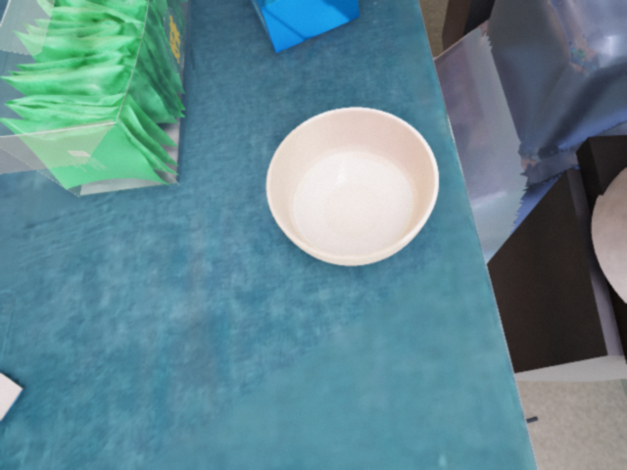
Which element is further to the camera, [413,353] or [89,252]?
[89,252]

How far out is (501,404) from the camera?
270 millimetres

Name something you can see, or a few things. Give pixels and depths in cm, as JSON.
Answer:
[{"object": "white bowl", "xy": [344, 204], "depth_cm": 32.9}, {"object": "clear box", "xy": [101, 172], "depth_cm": 33.5}, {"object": "green sachet", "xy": [28, 113], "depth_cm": 29.5}]

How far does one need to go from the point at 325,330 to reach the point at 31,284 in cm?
24.7

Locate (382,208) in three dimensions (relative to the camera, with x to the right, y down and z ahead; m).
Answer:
(0.053, -0.021, 0.324)

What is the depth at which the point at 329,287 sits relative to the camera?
1.026ft

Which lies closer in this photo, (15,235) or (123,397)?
(123,397)

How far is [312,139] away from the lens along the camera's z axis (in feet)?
1.026

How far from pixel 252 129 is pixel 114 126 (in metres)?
0.127

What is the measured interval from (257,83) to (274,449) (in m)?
0.310

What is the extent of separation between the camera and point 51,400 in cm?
30.8

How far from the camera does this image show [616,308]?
0.280m

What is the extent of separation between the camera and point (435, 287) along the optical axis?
0.303m

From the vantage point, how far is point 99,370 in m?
0.312

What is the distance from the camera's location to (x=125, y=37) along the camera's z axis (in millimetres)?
300

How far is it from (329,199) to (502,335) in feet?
0.520

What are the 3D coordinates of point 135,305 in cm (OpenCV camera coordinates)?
(-13.9, 5.5, 32.7)

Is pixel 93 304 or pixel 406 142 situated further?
pixel 93 304
